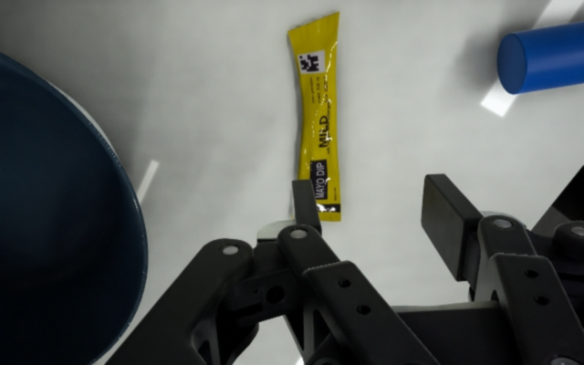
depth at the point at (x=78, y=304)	249 mm
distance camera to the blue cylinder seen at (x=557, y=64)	214 mm
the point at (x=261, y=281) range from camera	120 mm
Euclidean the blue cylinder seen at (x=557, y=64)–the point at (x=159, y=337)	210 mm
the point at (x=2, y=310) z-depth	256 mm
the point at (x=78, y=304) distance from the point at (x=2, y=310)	45 mm
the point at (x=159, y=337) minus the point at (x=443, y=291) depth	-208 mm
